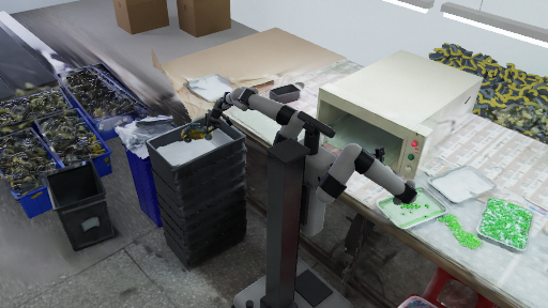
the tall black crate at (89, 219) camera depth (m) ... 2.67
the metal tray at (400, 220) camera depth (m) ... 2.02
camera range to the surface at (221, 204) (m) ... 2.51
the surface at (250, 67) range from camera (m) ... 3.26
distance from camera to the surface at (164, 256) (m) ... 2.74
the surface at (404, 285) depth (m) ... 2.61
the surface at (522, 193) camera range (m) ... 2.19
